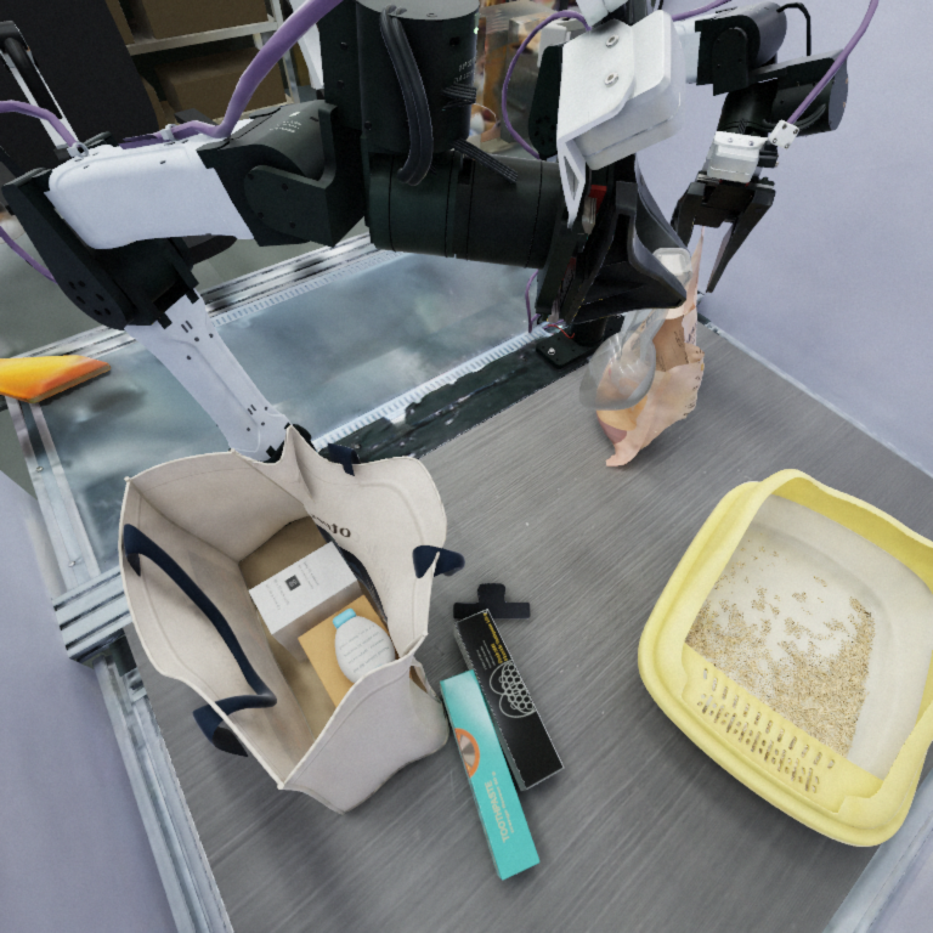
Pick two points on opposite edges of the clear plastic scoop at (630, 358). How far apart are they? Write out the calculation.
Real span ≈ 5.2 cm
Edge pixels: (595, 351), (655, 364)
Span in pixels = sqrt((655 - 595)^2 + (364 - 351)^2) = 61 px
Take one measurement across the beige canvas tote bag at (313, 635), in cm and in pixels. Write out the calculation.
Real span ≈ 36.3 cm
Edge pixels: (255, 460), (368, 797)
Span in pixels = sqrt((368 - 255)^2 + (797 - 460)^2) = 355 px
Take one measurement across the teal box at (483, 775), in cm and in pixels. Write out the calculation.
Real span ≈ 4.2 cm
Edge pixels: (468, 780), (507, 768)
Span in pixels = sqrt((507 - 468)^2 + (780 - 768)^2) = 41 px
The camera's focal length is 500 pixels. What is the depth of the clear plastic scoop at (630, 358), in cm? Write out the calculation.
Distance from the camera = focal length * real span / span in pixels = 500 * 5.2 / 61 = 42.6 cm
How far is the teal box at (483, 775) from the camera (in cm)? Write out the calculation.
Distance from the camera = focal length * real span / span in pixels = 500 * 4.2 / 41 = 51.2 cm
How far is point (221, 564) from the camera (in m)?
0.623
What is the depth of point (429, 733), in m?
0.526
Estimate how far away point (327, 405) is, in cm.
85.4
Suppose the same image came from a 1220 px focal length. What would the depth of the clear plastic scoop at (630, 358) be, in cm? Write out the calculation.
Distance from the camera = focal length * real span / span in pixels = 1220 * 5.2 / 61 = 104.0 cm
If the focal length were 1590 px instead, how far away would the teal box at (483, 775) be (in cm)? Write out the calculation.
Distance from the camera = focal length * real span / span in pixels = 1590 * 4.2 / 41 = 162.9 cm
